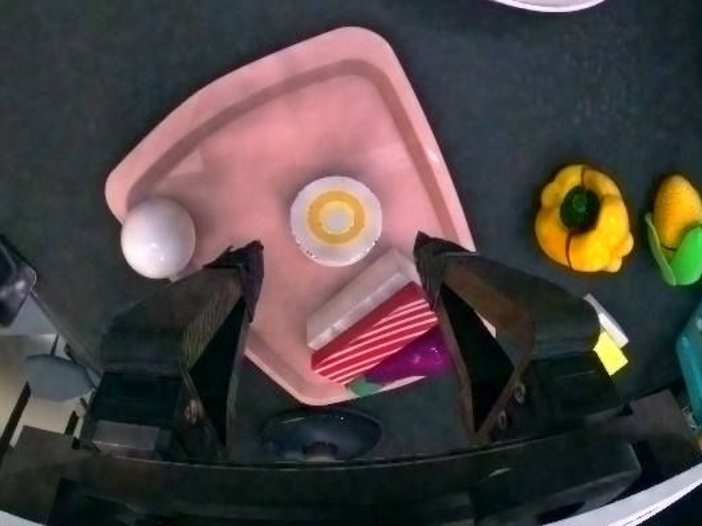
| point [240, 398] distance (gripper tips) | 20 cm |
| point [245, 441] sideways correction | 8 cm left |
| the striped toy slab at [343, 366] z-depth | 20 cm |
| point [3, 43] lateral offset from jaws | 16 cm left |
